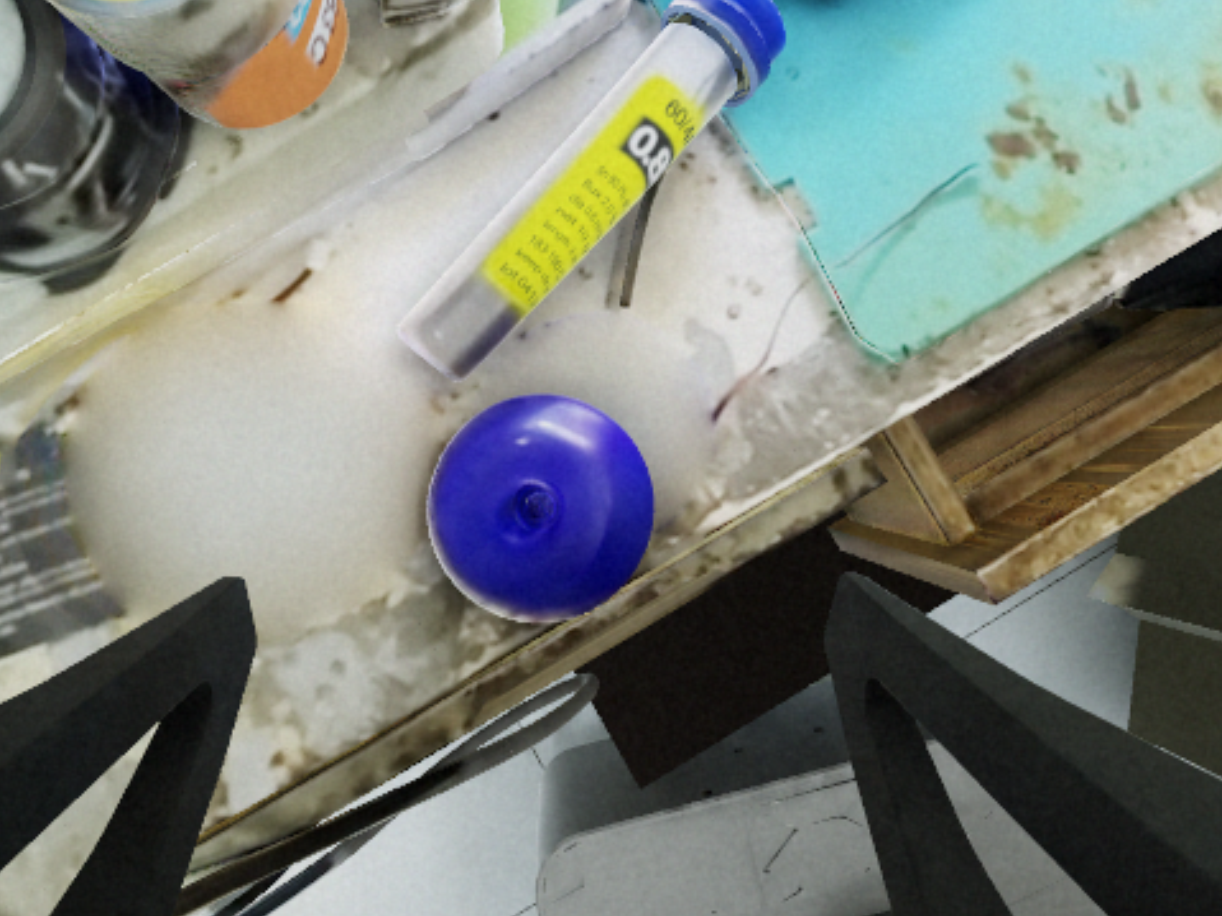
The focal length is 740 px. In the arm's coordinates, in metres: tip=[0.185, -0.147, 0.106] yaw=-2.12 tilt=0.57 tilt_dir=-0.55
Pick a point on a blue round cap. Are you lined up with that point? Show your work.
Blue round cap: at (575, 478)
Spot straight below the gripper: (543, 567)
Offset right in the picture ≈ 0.007 m
Offset up in the picture ≈ 0.018 m
Picture right, in the arm's axes = (cos(yaw), sin(yaw)) = (cos(-2.12), sin(-2.12)) = (-0.522, -0.853)
Picture up, in the arm's axes = (-sin(yaw), cos(yaw)) = (0.853, -0.522)
Move = offset right · picture right + offset up · picture up = 0.007 · (-0.522, -0.853) + 0.018 · (0.853, -0.522) = (0.012, -0.015) m
Target = tip + move = (0.185, -0.147) + (0.012, -0.015) = (0.197, -0.162) m
Length of the move = √(0.012² + (-0.015)²) = 0.019 m
Lined up (within 0.02 m)? 0.019 < 0.02, so yes
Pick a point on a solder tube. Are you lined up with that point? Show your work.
Solder tube: at (470, 292)
Spot straight below the gripper: (543, 567)
Offset right in the picture ≈ -0.016 m
Offset up in the picture ≈ 0.056 m
Picture right, in the arm's axes = (cos(yaw), sin(yaw)) = (cos(-2.12), sin(-2.12)) = (-0.522, -0.853)
Picture up, in the arm's axes = (-sin(yaw), cos(yaw)) = (0.853, -0.522)
Move = offset right · picture right + offset up · picture up = -0.016 · (-0.522, -0.853) + 0.056 · (0.853, -0.522) = (0.056, -0.016) m
Target = tip + move = (0.185, -0.147) + (0.056, -0.016) = (0.241, -0.163) m
Length of the move = √(0.056² + (-0.016)²) = 0.058 m
Lined up (within 0.02 m)? 0.058 ≥ 0.02, so no
